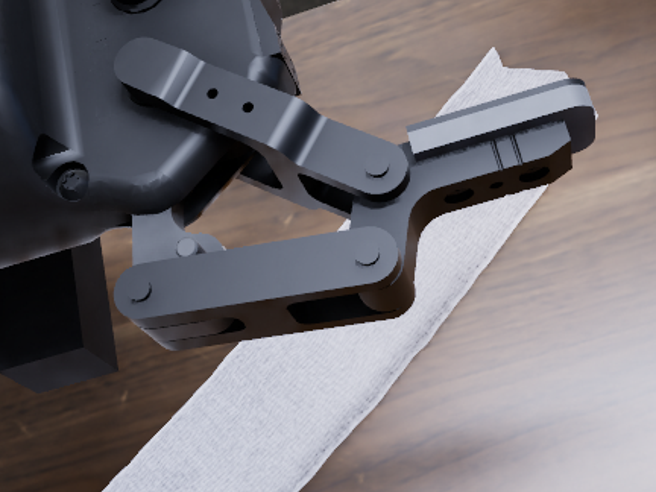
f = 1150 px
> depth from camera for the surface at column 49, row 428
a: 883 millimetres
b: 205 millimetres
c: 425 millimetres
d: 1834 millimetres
c: 425 millimetres
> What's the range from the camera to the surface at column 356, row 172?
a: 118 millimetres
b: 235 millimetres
b: 235 millimetres
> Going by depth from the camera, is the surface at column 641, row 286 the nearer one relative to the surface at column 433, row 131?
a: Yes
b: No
b: No
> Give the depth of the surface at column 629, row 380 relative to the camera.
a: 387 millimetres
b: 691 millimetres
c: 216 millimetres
a: 387 millimetres
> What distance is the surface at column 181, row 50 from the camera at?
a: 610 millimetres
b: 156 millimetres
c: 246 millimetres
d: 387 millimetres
c: 246 millimetres
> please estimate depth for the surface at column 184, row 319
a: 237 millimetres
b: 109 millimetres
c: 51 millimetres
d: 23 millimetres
a: 237 millimetres
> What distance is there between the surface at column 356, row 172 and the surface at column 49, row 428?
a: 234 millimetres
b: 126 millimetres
a: 234 millimetres
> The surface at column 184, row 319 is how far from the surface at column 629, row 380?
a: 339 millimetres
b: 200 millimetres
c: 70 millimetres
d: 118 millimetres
b: 200 millimetres
